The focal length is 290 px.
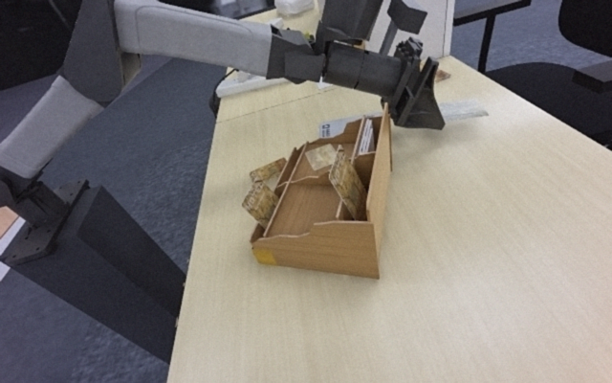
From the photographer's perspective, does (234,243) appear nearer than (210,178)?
Yes

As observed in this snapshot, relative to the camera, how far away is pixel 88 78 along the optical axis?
0.363m

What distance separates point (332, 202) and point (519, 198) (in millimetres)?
239

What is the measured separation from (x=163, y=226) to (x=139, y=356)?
0.701m

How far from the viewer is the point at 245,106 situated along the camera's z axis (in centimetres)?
76.5

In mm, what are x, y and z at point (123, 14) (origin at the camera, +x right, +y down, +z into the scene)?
(-208, -202, 335)

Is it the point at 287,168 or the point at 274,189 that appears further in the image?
the point at 287,168

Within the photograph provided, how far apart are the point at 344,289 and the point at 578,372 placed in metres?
0.205

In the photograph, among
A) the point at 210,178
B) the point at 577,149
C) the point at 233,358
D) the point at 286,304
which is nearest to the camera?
the point at 233,358

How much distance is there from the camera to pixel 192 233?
1556 millimetres

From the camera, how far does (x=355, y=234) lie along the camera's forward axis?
0.288 metres

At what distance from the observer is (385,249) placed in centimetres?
36.2

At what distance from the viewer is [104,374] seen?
3.617ft

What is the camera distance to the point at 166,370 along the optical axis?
1.062 meters

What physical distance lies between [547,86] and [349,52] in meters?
0.940

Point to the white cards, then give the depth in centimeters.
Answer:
(367,144), 36.9 centimeters

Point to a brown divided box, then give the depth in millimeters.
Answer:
(347,248), 309 millimeters

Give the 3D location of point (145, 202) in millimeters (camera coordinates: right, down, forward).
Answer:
(-1016, 70, 1859)

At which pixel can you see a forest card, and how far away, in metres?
(343,183), 0.300 metres

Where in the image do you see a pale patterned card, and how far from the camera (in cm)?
(324, 159), 42.7 cm

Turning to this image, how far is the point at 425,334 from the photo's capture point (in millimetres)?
284
